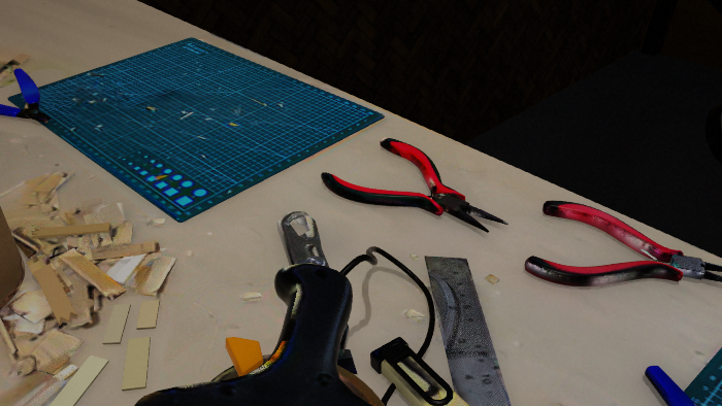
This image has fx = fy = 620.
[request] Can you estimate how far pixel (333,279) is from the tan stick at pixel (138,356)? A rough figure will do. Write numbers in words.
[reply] five inches
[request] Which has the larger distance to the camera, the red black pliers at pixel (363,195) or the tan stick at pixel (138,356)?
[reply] the red black pliers
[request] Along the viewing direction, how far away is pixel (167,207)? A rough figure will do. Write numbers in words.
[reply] seventeen inches
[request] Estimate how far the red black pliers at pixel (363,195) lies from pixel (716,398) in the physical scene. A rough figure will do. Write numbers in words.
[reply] nine inches
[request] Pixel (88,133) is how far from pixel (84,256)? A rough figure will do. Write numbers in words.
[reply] seven inches
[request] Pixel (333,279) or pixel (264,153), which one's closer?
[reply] pixel (333,279)
